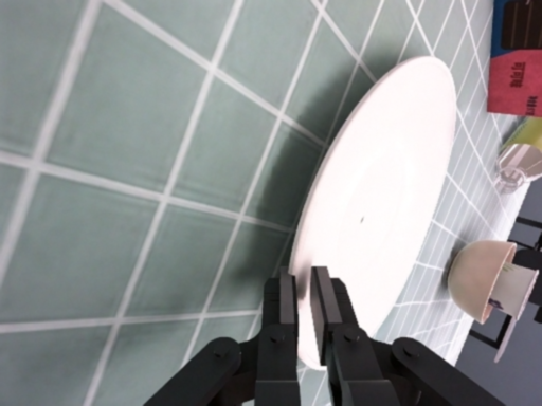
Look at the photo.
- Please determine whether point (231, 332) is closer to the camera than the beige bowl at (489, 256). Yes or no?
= yes
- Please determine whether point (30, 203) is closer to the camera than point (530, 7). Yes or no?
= yes
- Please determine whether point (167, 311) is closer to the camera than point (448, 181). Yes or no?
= yes
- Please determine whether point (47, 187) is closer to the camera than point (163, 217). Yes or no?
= yes
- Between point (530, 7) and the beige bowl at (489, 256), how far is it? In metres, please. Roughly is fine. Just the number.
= 0.28
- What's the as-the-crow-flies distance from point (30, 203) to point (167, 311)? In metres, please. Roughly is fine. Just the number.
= 0.07
